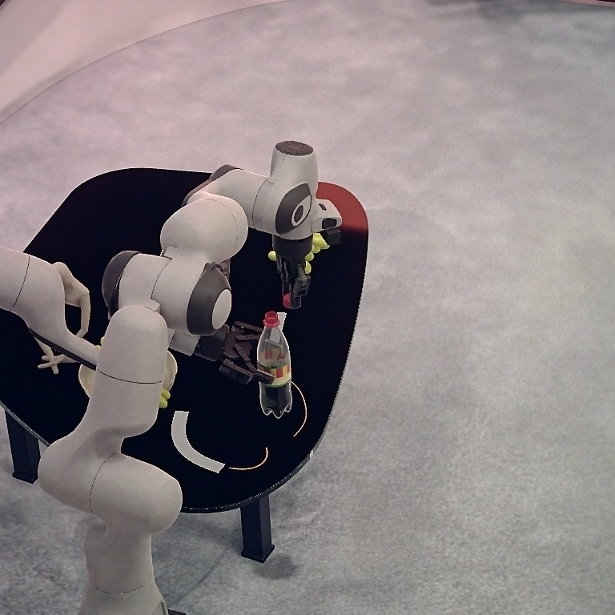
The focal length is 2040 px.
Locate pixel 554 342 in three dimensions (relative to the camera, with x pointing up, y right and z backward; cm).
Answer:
(-8.1, 57.6, -474.6)

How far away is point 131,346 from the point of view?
3.212 meters

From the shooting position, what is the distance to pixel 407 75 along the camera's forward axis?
18.826 feet

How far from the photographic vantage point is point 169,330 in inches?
148.96

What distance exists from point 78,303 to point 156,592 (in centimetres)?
83.8

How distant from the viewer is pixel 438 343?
4756 mm

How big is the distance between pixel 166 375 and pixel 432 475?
670 mm

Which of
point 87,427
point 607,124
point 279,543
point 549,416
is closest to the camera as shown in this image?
point 87,427

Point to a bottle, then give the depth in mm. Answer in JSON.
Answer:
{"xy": [275, 351], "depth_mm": 3873}

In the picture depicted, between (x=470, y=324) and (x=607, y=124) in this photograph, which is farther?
(x=607, y=124)

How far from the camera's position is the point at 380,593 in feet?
13.485

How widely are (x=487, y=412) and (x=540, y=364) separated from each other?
0.703 feet

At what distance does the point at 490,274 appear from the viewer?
4.969m

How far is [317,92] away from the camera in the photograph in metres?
5.681

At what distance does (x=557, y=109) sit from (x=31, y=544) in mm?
2092

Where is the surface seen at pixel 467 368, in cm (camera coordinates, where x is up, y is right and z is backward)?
(-14.1, 36.7, -467.9)

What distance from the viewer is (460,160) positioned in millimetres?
5379

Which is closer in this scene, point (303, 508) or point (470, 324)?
point (303, 508)
